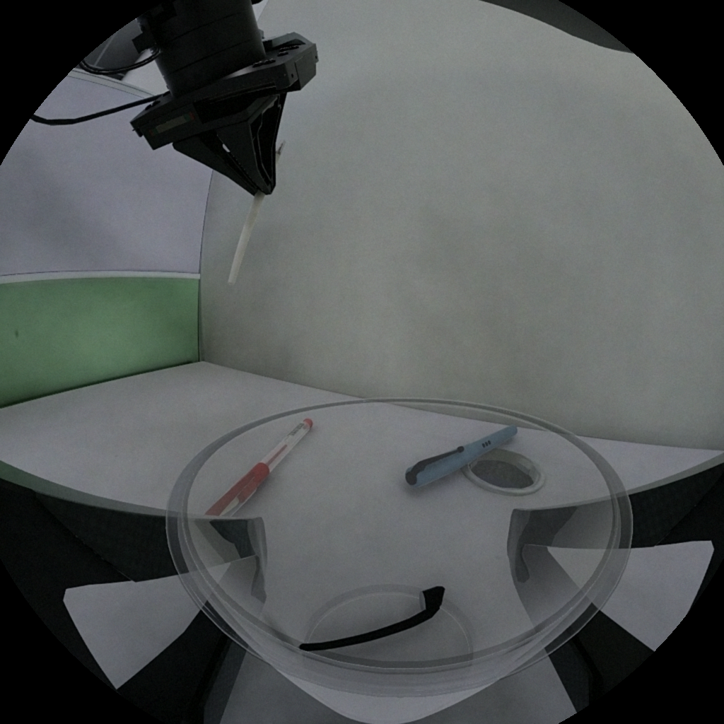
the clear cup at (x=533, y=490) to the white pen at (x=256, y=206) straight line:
21.4 centimeters
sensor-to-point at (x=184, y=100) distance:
7.7 centimeters
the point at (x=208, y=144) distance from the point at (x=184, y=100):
3.5 centimeters
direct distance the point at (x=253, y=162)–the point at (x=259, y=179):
2.1 centimeters
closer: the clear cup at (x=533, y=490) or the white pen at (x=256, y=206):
the clear cup
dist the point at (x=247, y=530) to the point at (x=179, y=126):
18.1 centimeters
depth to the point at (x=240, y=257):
16.4 centimeters
